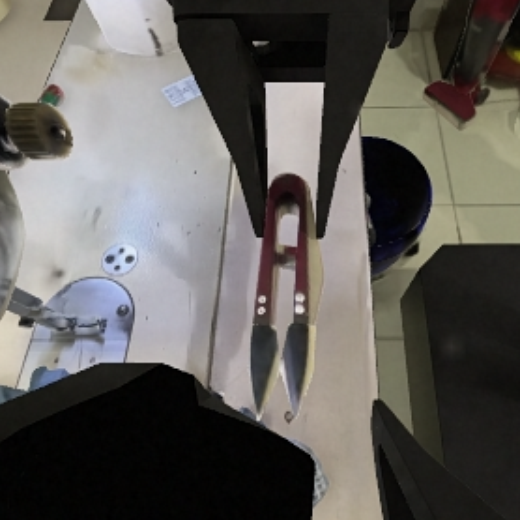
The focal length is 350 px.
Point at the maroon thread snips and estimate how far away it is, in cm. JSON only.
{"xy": [307, 287], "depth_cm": 15.0}
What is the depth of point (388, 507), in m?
0.108
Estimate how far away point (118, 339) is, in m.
0.225
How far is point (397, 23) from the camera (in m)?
0.151
